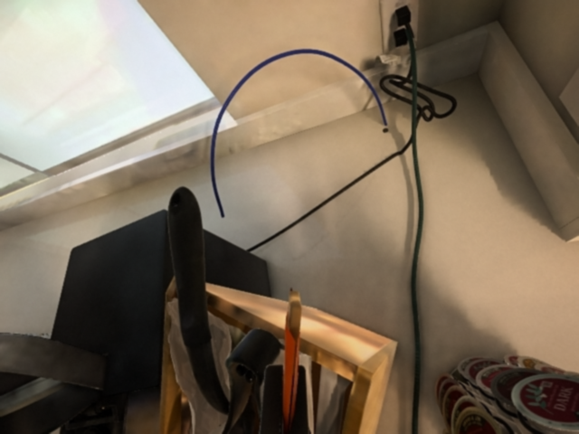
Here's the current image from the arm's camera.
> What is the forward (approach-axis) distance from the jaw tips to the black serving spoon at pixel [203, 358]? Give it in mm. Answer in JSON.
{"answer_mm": 54}
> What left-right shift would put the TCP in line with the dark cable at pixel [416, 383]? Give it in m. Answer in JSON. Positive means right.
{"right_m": 0.211}
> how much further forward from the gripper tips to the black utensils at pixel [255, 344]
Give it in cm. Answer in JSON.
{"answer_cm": 3.8}
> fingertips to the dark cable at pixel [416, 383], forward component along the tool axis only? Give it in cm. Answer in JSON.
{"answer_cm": 18.9}
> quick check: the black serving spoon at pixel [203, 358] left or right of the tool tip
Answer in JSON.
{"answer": "left"}
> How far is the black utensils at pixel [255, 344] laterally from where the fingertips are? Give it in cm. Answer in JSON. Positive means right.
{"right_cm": -1.8}
